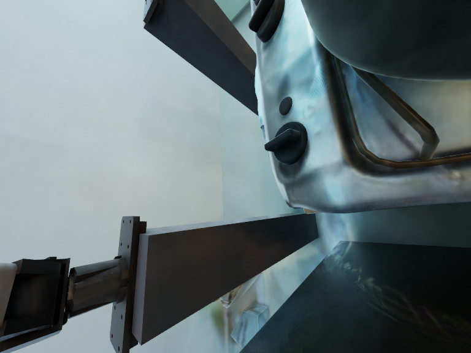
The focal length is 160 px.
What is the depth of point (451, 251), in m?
0.538
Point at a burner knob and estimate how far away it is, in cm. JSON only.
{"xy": [272, 13], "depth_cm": 18.9}
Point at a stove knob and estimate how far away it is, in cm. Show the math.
Pixel: (289, 154)
Endpoints: (276, 158), (304, 127)
Apparent size = √((304 - 276)² + (158 - 127)²) = 42 px
Physical size ≈ 4.4 cm
Distance from the camera = focal length × physical size / apparent size = 160 × 4.4 / 42 = 16.8 cm
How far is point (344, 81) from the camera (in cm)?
13.5
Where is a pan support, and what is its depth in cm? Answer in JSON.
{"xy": [425, 128], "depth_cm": 7.5}
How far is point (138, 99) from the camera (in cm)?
102.6
